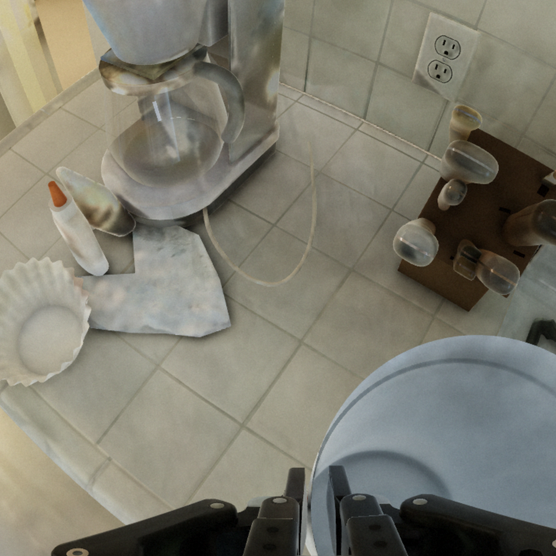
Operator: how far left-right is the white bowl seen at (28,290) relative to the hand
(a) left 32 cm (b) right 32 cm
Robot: a
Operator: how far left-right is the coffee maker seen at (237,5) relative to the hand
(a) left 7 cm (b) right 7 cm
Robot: a
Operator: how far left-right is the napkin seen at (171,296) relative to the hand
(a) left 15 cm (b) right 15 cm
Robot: a
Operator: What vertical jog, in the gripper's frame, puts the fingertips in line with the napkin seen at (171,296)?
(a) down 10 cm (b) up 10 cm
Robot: b
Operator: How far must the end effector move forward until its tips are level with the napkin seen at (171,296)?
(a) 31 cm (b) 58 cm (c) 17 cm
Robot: a
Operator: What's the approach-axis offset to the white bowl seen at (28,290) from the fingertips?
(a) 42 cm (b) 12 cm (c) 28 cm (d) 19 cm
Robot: c
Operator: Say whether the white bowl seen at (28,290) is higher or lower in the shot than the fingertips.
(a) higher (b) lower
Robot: a
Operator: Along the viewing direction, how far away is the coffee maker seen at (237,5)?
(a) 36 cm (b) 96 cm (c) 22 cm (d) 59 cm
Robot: a
